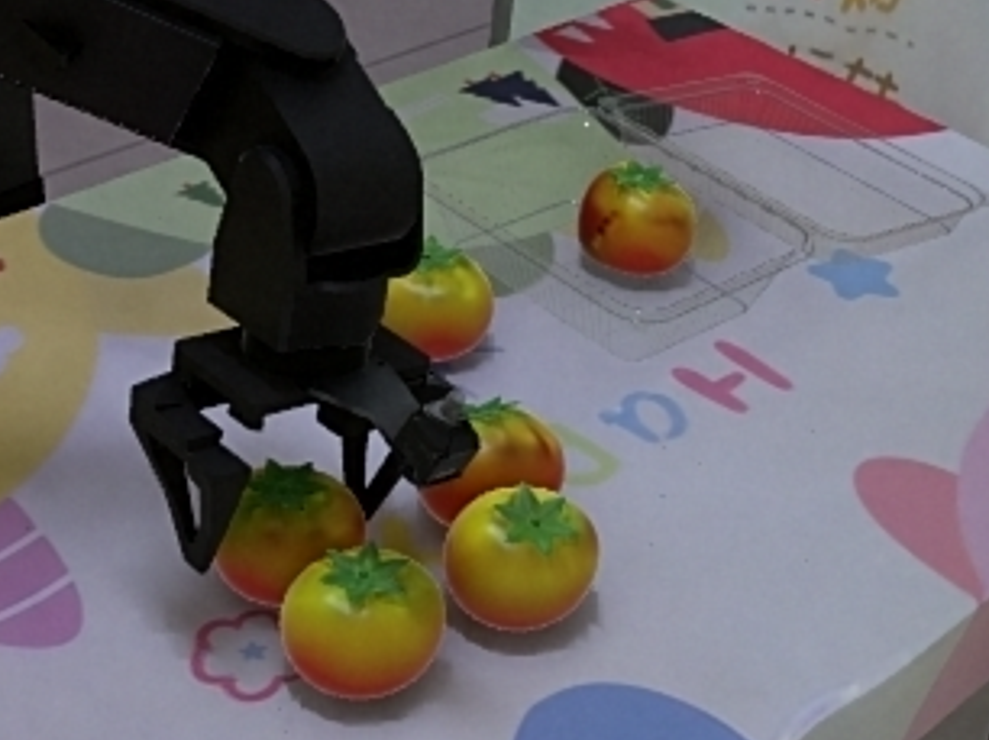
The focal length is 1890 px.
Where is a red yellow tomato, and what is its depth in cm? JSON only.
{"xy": [509, 538], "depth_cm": 86.9}
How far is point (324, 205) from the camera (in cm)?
76.9
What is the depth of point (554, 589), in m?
0.88
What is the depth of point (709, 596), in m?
0.94
